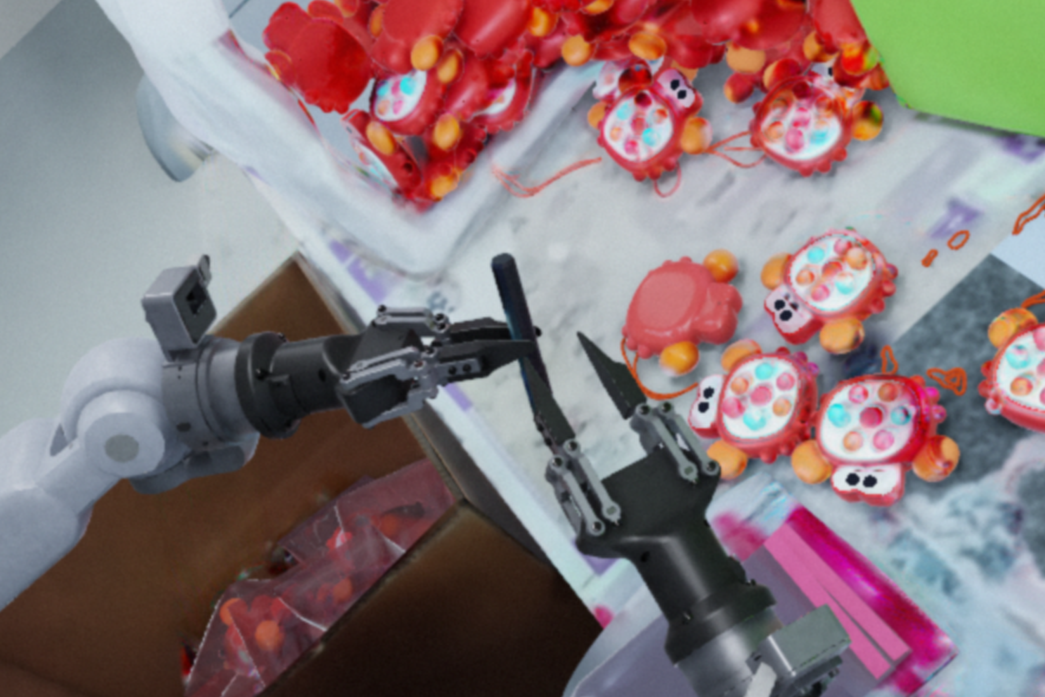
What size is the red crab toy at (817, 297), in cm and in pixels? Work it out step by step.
Physical size ≈ 9.7 cm
Endpoints: (781, 334), (873, 242)
Size in the image = √((873 − 781)² + (334 − 242)²) = 130 px
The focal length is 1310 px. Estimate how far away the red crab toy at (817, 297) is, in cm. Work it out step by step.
Distance = focal length × physical size ÷ size in the image = 1310 × 9.7 ÷ 130 = 97.7 cm
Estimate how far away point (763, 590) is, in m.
0.72
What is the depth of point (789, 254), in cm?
103.4
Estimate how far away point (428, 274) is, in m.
1.26
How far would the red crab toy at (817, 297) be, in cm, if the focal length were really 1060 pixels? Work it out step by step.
Distance = focal length × physical size ÷ size in the image = 1060 × 9.7 ÷ 130 = 79.1 cm
